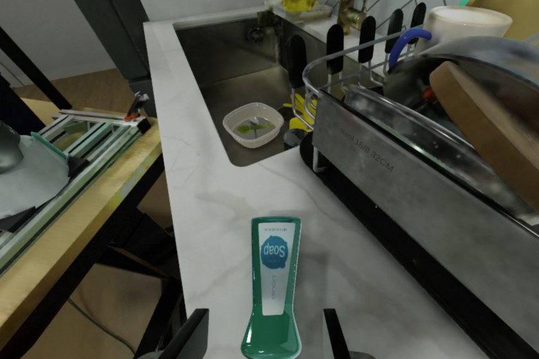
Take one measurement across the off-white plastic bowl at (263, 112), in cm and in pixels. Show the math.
Real span ~ 16.4 cm
Edge pixels: (235, 140), (271, 107)
Apparent span = sqrt((271 - 235)**2 + (140 - 107)**2) = 49 px
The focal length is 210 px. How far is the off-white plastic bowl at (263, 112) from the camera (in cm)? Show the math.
Depth = focal length * real span / apparent span = 210 * 16.4 / 49 = 70.3 cm
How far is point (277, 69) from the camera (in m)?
0.974
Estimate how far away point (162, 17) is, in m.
0.726
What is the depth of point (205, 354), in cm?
16.2
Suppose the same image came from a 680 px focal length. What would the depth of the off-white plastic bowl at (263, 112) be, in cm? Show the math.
Depth = focal length * real span / apparent span = 680 * 16.4 / 49 = 227.6 cm
